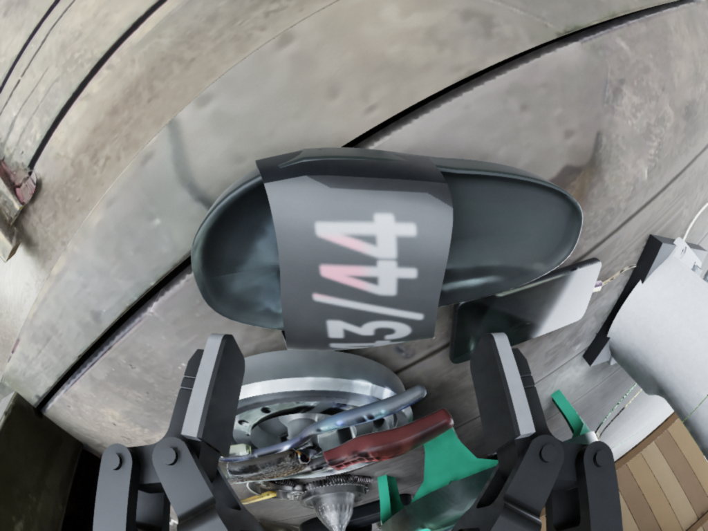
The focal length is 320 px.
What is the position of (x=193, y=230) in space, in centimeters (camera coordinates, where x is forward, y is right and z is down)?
(15.8, -8.8, -1.9)

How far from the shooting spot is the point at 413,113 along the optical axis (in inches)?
6.38

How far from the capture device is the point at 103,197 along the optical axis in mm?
136

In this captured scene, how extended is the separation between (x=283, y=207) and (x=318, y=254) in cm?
2.2

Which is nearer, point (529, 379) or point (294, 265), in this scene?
point (529, 379)

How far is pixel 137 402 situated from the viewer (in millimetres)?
232

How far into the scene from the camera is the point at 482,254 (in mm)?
167

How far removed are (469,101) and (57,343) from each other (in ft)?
1.164

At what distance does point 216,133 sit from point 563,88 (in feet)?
0.652

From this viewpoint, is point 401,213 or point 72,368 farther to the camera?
point 72,368

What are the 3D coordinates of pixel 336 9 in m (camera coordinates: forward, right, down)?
(0.111, -0.008, -0.117)

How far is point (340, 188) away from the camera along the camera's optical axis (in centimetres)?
11.1

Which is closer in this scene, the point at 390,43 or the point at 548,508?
the point at 548,508

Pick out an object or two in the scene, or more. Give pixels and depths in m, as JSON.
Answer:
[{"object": "wire brush", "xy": [399, 444], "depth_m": 0.220}, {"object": "black slide sandal", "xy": [328, 274], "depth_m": 0.118}]

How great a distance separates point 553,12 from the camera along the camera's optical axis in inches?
4.51

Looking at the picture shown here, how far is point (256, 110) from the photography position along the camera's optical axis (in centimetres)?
13.2

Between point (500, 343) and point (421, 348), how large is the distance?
152 millimetres

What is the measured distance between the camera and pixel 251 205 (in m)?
0.129
